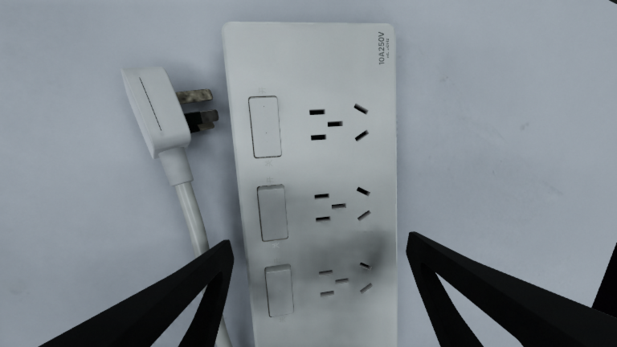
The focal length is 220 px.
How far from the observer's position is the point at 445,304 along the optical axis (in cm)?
9.1

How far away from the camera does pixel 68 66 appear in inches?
4.69

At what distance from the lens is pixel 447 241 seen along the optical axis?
0.542ft

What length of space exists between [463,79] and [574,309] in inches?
5.63

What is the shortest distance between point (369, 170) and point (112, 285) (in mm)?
169

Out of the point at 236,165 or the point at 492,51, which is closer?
the point at 236,165

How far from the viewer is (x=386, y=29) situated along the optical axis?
114mm

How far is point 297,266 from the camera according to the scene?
0.124 metres

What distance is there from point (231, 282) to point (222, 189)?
6.2cm

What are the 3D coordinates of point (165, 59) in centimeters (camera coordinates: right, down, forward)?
(-7.9, -6.3, 12.5)

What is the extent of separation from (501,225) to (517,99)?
9.2 centimetres

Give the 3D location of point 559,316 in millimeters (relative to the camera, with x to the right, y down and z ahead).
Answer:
(56, 32, 50)

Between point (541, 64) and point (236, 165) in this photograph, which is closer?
point (236, 165)

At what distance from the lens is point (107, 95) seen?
4.86 inches

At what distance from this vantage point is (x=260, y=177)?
11.5 cm

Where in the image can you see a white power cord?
(157, 100)

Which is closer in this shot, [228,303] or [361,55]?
[361,55]

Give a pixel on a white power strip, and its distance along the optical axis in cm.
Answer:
(321, 221), 12.4 cm

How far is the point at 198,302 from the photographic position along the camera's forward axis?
14.6 cm
